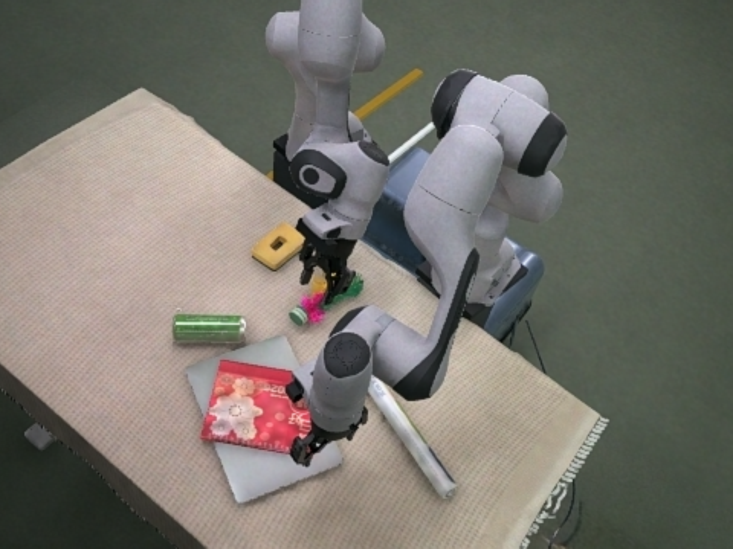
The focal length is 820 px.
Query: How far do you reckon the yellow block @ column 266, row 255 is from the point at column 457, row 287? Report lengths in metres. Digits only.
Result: 0.69
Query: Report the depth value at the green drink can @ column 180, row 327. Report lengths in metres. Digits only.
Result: 1.64
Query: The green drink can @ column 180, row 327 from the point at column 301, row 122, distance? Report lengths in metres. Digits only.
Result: 0.57
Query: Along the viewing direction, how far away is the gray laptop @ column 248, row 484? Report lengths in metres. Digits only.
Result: 1.50
